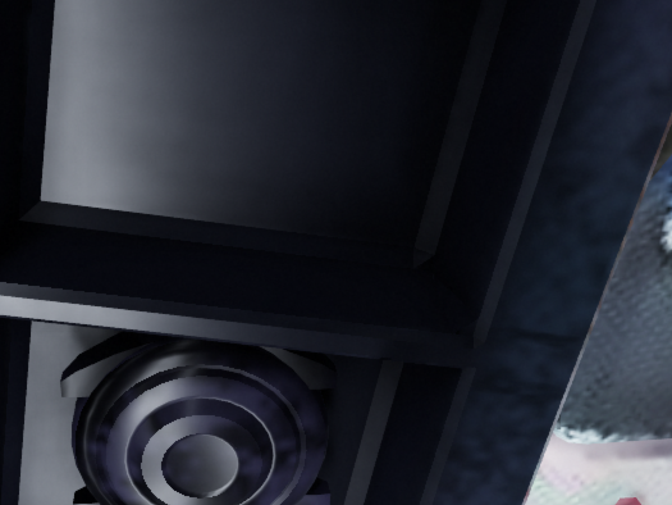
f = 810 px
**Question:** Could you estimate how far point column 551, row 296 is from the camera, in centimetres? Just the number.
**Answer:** 11.2

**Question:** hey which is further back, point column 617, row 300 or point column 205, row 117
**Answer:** point column 617, row 300

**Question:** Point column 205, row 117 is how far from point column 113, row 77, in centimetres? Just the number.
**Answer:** 1.4

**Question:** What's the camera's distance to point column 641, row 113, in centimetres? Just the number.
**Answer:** 10.3

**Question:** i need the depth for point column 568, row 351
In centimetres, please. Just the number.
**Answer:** 11.6

